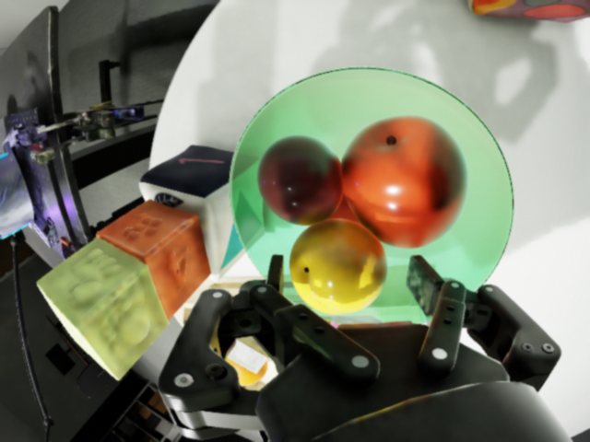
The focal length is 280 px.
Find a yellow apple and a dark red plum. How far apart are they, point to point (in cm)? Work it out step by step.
Yellow apple: pixel (343, 251), depth: about 13.8 cm
Dark red plum: pixel (311, 170), depth: about 13.6 cm
Difference in the image plane: about 4.4 cm
Depth difference = 13.8 - 13.6 = 0.2 cm
Distance = sqrt(difference in the image plane^2 + depth difference^2) = sqrt(4.4^2 + 0.2^2) = 4.4 cm
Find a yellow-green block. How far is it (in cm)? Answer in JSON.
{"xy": [103, 317], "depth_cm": 11.0}
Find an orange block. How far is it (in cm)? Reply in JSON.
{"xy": [164, 252], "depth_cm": 15.2}
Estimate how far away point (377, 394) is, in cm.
6.4
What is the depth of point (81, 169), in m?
0.403
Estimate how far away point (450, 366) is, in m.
0.064
